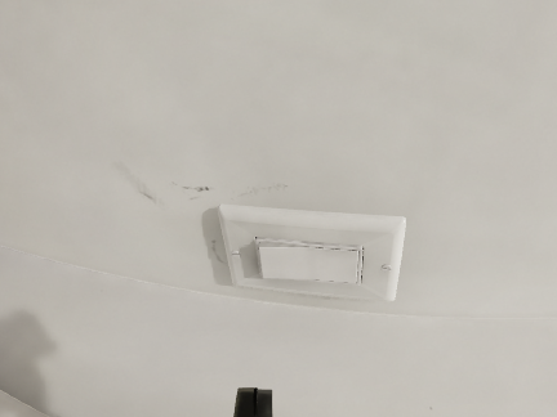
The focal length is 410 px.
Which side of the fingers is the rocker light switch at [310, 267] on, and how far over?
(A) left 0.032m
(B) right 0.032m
B

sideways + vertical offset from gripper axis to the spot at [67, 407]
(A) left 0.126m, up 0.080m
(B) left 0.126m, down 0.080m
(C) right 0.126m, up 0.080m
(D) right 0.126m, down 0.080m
B

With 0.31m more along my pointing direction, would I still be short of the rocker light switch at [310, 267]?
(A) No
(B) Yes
A

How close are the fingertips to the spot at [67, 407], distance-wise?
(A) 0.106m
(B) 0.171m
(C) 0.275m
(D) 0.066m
B

